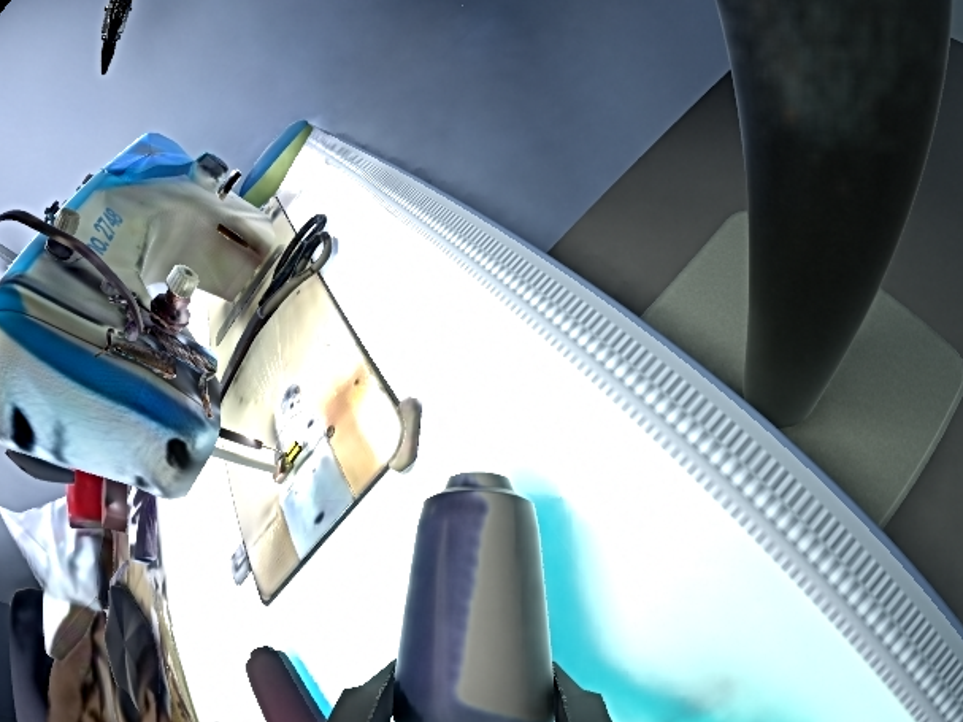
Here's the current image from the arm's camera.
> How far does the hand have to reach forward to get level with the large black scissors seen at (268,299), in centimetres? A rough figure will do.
22 centimetres
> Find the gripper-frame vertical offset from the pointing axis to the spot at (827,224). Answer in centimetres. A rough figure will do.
Up 21 centimetres
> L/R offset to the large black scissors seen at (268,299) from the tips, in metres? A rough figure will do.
Left 0.21 metres
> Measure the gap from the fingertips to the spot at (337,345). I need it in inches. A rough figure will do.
9 inches
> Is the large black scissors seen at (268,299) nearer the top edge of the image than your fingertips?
Yes
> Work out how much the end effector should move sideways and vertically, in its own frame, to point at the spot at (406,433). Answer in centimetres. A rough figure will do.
Left 4 centimetres and up 9 centimetres
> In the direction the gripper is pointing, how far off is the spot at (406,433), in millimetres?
85 millimetres
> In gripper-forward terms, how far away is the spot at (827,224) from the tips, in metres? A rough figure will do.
0.03 metres
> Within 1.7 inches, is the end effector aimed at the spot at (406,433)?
No
